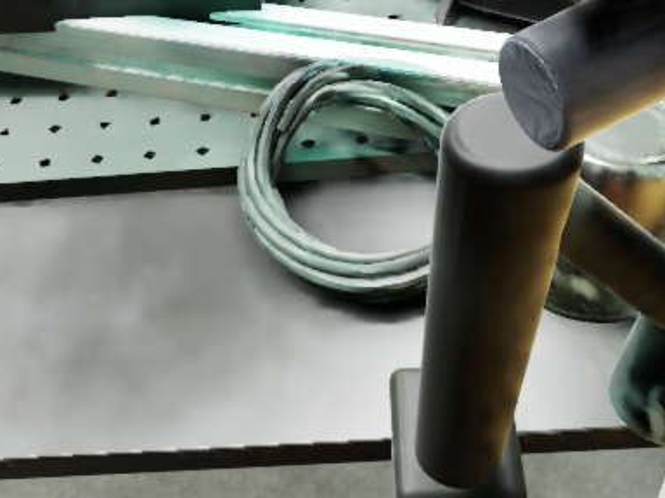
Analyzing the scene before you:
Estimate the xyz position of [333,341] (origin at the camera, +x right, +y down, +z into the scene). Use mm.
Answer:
(0, 37, 313)

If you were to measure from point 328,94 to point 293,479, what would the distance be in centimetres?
84.1

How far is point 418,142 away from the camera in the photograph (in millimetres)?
371

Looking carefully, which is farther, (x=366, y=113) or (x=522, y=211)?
(x=366, y=113)

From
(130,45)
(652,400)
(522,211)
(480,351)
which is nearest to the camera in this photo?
(522,211)

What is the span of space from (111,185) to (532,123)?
0.971 feet

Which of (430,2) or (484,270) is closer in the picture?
(484,270)

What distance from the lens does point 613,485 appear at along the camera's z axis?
106.8cm

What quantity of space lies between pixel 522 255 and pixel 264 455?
15.3 cm

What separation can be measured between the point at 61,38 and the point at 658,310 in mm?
315

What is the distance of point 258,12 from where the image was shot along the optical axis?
1.243 ft

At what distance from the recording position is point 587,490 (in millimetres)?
1064

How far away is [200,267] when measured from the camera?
0.34 metres

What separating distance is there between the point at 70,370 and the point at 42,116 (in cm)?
15.3

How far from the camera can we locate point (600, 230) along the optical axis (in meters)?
0.18

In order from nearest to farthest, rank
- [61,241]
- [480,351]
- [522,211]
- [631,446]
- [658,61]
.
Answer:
[658,61]
[522,211]
[480,351]
[631,446]
[61,241]

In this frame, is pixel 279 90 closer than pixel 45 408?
No

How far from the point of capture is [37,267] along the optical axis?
1.137ft

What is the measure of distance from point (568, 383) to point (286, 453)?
0.11m

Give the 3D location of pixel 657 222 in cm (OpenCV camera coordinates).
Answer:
(11.4, -0.9, 28.0)

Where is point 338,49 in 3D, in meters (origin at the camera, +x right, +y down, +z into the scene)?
(0.003, -0.090, 0.356)

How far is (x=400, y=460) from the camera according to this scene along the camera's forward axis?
0.887 feet

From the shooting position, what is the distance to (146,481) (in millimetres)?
1092
